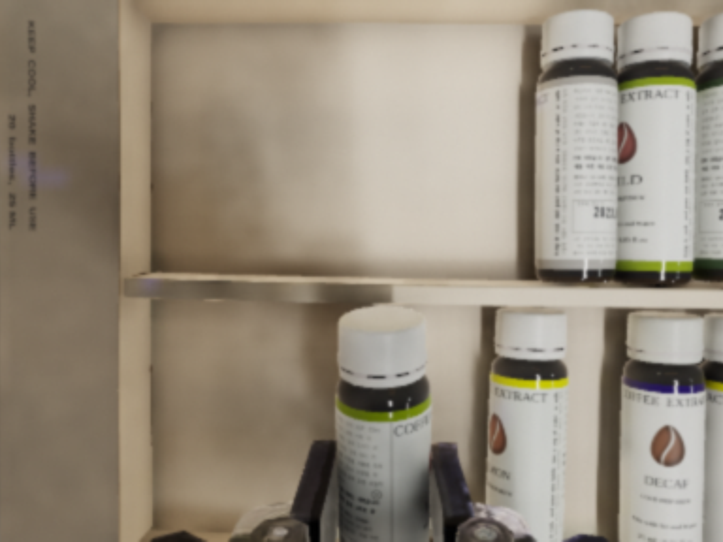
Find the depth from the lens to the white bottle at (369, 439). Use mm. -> 149mm
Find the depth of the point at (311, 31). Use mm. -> 207mm
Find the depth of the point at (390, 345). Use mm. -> 144mm
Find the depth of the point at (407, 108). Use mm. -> 206mm
